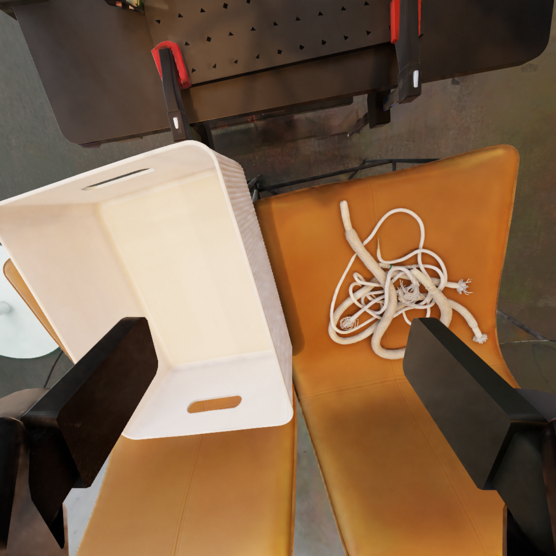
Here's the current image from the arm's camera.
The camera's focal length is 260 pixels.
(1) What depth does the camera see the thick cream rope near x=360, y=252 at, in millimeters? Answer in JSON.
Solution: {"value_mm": 473}
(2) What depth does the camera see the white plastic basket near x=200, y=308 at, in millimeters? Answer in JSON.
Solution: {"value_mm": 506}
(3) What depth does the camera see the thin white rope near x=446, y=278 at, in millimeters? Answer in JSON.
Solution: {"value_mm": 485}
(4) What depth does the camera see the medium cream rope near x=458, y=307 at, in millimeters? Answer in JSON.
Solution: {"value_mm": 508}
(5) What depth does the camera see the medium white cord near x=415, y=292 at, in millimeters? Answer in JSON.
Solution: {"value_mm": 487}
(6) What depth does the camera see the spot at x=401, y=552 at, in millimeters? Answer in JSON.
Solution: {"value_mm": 341}
